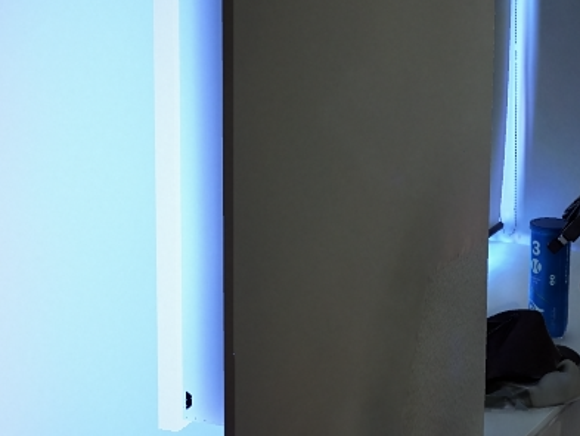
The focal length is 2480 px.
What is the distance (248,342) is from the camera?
3047mm

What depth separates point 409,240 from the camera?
3.51m

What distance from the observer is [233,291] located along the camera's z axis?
299.1cm

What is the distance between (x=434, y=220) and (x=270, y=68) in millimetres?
650

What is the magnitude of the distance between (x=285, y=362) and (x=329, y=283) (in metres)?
0.15

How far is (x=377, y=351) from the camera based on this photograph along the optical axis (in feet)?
11.30

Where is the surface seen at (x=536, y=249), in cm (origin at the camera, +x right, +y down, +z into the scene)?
(44.8, 5.6, 449.9)

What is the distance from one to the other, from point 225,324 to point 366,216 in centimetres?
43.5

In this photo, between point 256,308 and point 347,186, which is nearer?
point 256,308

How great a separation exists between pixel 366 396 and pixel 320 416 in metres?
0.16

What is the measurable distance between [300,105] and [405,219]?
42.9 cm

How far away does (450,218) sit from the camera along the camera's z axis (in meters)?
3.65

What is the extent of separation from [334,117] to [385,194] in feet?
0.76

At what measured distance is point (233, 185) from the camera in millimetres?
2957

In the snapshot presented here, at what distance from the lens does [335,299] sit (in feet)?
10.78

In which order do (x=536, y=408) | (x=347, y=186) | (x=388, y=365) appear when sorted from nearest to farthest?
(x=347, y=186) → (x=388, y=365) → (x=536, y=408)

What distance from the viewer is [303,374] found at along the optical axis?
3.21m

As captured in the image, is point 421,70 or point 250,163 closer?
point 250,163

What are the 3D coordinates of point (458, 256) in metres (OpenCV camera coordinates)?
(0.251, 0.057, 3.701)

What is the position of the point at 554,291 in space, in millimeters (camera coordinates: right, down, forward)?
(481, 134, 4507)

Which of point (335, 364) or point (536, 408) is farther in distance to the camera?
point (536, 408)

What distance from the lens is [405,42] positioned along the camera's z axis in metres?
3.41

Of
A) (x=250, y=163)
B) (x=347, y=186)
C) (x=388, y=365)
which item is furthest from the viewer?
(x=388, y=365)
